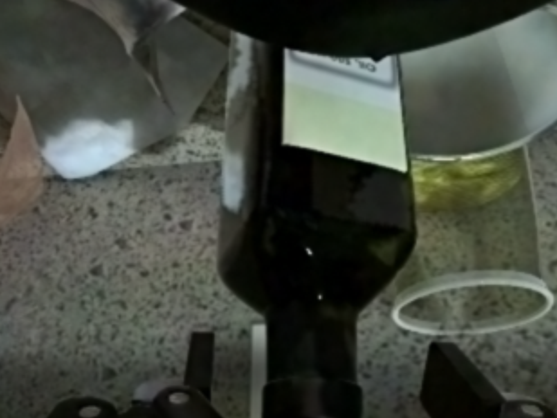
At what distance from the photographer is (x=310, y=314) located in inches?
6.12

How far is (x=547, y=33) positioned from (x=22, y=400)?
1.337 feet

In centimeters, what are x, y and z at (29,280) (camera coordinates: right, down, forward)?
(-20.9, 6.3, 42.3)

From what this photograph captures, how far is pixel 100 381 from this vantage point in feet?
1.216

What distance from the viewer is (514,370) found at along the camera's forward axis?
34.5 cm

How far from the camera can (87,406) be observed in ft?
0.345

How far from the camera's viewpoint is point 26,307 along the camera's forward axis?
0.410 metres

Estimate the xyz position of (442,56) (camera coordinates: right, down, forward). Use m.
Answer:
(0.095, -0.085, 0.348)

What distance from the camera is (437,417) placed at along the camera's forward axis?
15.1cm

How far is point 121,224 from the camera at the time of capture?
441mm

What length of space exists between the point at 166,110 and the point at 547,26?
241 mm

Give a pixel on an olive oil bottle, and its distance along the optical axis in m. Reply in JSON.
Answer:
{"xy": [303, 170], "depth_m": 0.161}

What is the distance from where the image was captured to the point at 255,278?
16.3 centimetres

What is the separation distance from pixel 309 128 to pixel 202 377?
0.082 m
